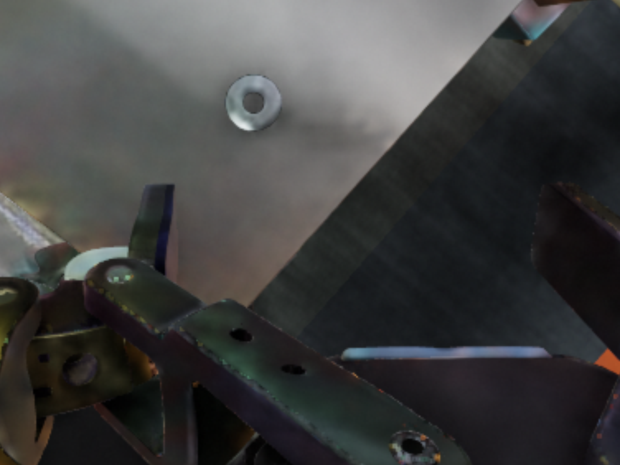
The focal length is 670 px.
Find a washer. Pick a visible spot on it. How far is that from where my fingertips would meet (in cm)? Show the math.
Where the fingertips would meet: pixel (344, 198), depth: about 17.1 cm
Washer: pixel (244, 122), depth: about 22.5 cm
Ahead = object depth - fingertip depth = 22.5 - 17.1 = 5.4 cm
Right of the fingertips: about -2.3 cm
Down from the fingertips: about -2.0 cm
Distance = sqrt(ahead^2 + right^2 + down^2) = sqrt(5.4^2 + (-2.3)^2 + (-2.0)^2) = 6.2 cm
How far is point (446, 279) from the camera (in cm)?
111.8
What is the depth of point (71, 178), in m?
0.230
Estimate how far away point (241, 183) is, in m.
0.231
